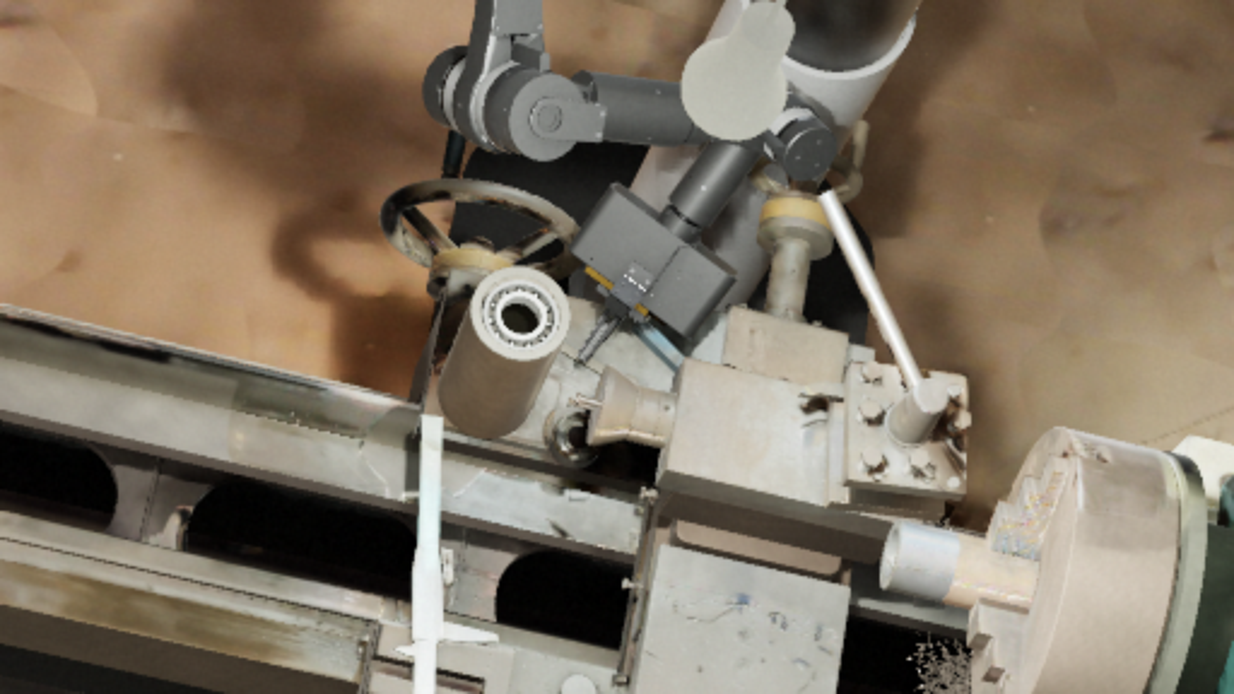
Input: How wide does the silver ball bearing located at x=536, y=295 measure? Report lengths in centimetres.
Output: 7 cm.
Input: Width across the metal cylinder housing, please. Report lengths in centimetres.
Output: 9 cm.
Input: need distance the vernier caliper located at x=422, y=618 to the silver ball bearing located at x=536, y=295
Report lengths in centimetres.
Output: 31 cm.
